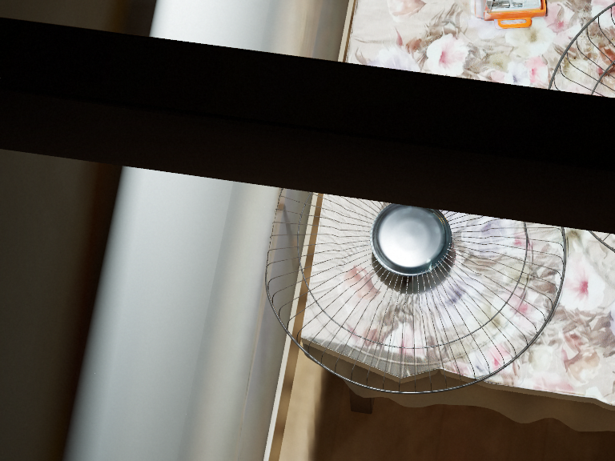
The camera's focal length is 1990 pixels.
Compared to point <181, 190>, how much farther from the lens is the orange socket case at <535, 8>?
=> approx. 113 cm
Compared to point <70, 209>, how much farther from the lens is point <186, 306>?
=> approx. 78 cm
Compared to point <162, 308>, how much farther from the lens is point <416, 269>?
=> approx. 93 cm
Compared to point <62, 386>, how much farther from the lens is point <524, 398>?
=> approx. 147 cm
Give the 3D distance separating point <416, 269> and the orange socket case at <535, 8>.
=> approx. 55 cm
